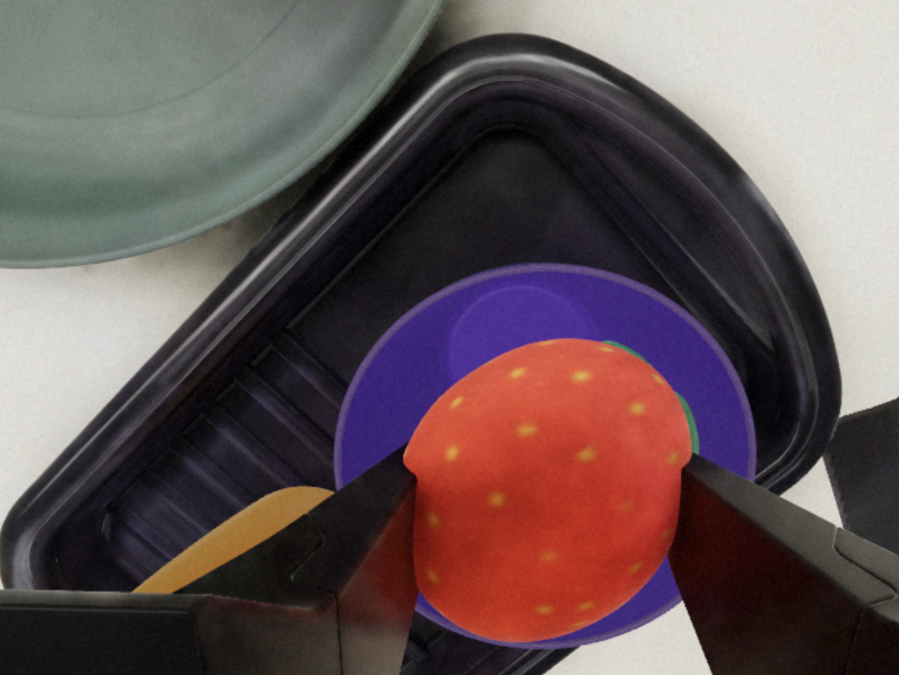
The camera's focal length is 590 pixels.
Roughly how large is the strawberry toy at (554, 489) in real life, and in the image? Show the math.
True size ≈ 4.5 cm
Opposite edges: (540, 340), (569, 632)
Size in pixels = √((569 − 540)² + (632 − 340)²) = 293 px
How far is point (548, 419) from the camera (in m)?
0.085
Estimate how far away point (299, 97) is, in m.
0.166
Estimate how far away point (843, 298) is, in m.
0.187
